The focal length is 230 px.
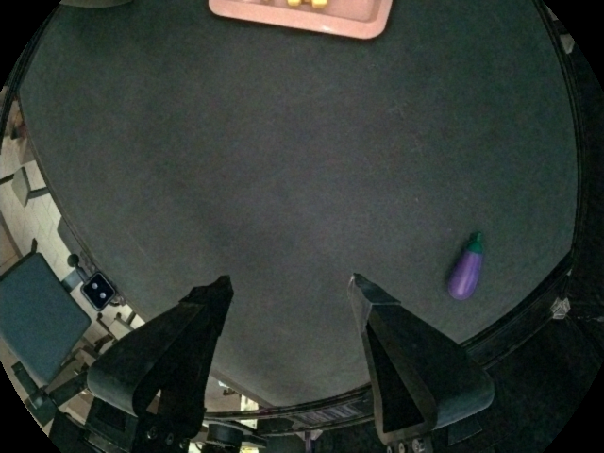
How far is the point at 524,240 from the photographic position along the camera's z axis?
0.694 ft

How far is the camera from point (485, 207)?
19.5cm

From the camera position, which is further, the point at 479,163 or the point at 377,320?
the point at 479,163

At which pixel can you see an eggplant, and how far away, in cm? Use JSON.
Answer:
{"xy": [468, 274], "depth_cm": 19.7}

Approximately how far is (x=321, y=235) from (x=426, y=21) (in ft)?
0.758

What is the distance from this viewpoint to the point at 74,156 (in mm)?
171

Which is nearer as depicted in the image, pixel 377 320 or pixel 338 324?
pixel 377 320

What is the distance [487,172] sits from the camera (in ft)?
0.586

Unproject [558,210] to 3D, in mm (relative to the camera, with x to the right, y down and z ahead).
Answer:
(401, -24, 190)

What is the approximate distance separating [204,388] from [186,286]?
0.634 feet

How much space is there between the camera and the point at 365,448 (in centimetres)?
36.7

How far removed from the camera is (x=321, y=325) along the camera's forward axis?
0.263 m

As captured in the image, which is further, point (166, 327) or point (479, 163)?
point (479, 163)

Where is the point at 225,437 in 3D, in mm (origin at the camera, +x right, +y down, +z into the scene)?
(-206, 564, 397)

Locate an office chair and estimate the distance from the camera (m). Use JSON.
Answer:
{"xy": [64, 316], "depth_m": 0.519}

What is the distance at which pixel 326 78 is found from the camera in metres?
0.154

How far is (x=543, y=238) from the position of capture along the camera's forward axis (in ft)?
0.690

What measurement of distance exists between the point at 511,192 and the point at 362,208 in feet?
0.641

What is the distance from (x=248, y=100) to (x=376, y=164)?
0.119 m
